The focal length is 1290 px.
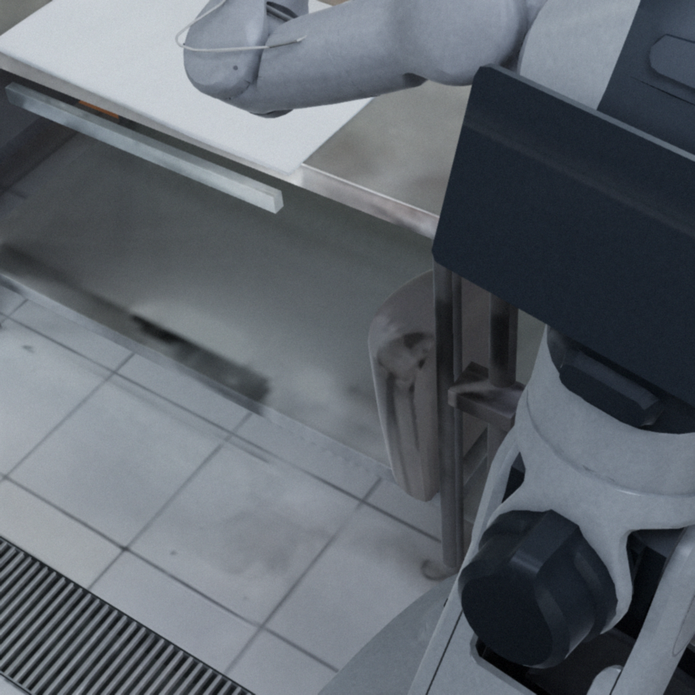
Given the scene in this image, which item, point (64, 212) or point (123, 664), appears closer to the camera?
point (123, 664)

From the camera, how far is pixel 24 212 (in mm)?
2632

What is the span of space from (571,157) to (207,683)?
153.0 cm

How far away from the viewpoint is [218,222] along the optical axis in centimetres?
256.8

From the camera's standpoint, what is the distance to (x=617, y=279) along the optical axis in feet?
3.118

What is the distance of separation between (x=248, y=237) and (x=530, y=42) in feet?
5.073

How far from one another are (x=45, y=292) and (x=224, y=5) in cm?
128.6

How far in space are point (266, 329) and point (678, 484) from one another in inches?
50.34

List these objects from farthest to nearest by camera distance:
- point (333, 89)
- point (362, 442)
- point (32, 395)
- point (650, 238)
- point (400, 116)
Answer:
point (32, 395) → point (362, 442) → point (400, 116) → point (333, 89) → point (650, 238)

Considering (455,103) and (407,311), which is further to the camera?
(407,311)

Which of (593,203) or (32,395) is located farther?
(32,395)

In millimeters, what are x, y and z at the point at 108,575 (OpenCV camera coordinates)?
(-425, 405, 2295)

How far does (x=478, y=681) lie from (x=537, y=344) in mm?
987

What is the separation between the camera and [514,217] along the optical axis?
99.0 cm

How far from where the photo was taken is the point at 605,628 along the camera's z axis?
4.092ft

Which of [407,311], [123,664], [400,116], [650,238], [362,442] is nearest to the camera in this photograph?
[650,238]

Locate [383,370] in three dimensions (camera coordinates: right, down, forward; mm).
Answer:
(52, 33, 1851)

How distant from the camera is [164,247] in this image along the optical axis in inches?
99.64

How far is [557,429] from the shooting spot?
1.208 m

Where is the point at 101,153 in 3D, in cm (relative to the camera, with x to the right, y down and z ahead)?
(-52.3, -41.4, 274.6)

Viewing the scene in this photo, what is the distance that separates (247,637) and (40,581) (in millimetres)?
464

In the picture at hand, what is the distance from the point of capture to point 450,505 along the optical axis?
6.798ft

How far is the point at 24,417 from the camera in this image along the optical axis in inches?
100.75
